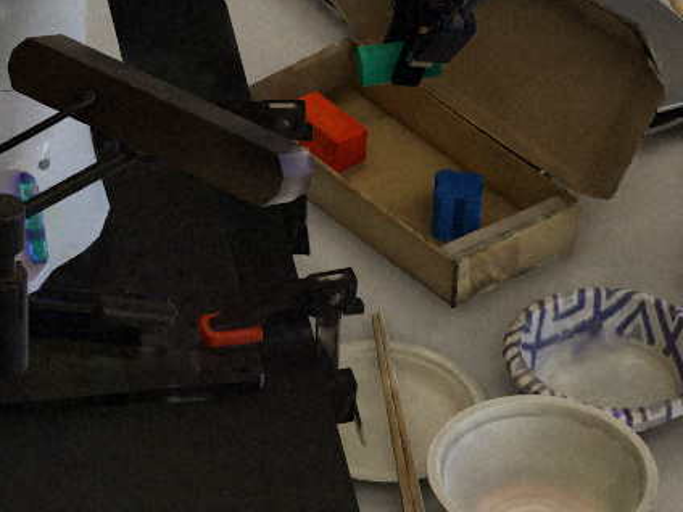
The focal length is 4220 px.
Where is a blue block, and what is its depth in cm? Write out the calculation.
Location: (466, 202)
Opposite edges: (432, 204), (481, 208)
Size in pixels = √((481 − 432)² + (208 − 204)²) = 49 px
Actual size ≈ 3.6 cm
Depth = focal length × actual size ÷ size in pixels = 4220 × 3.6 ÷ 49 = 310.0 cm
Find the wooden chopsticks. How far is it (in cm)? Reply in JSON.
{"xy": [409, 464], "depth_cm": 289.4}
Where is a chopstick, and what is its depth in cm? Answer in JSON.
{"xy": [398, 458], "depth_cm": 289.9}
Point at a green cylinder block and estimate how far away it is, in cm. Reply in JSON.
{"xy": [372, 60], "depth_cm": 309.4}
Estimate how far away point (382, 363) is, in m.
2.981
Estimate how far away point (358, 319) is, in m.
3.052
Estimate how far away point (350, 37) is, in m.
3.251
